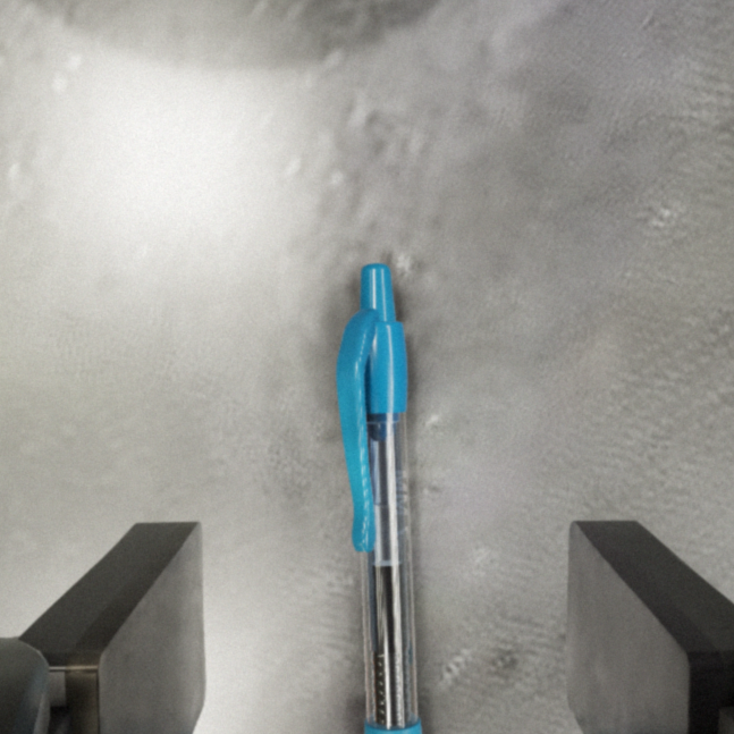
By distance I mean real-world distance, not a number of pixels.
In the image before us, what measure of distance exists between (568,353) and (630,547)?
9.1cm

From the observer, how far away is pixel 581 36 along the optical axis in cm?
17.4

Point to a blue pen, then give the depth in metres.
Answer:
(368, 420), 0.163 metres

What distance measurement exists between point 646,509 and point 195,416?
9.2 centimetres

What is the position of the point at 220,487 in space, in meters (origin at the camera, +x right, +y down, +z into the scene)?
(-0.029, 0.024, 0.173)

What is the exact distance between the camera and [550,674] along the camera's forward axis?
0.559ft

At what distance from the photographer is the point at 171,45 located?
17.6 cm

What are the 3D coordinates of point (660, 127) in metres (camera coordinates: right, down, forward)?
(0.059, -0.048, 0.173)

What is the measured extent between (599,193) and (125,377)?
0.336 ft

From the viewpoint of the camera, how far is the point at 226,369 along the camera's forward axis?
174 mm

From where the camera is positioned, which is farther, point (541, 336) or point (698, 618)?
point (541, 336)

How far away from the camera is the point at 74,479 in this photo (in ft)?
0.57

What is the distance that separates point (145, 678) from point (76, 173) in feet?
0.42

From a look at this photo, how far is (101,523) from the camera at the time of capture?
174 millimetres

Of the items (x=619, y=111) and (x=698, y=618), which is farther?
(x=619, y=111)

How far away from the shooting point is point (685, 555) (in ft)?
0.56

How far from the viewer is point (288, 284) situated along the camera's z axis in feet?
0.57
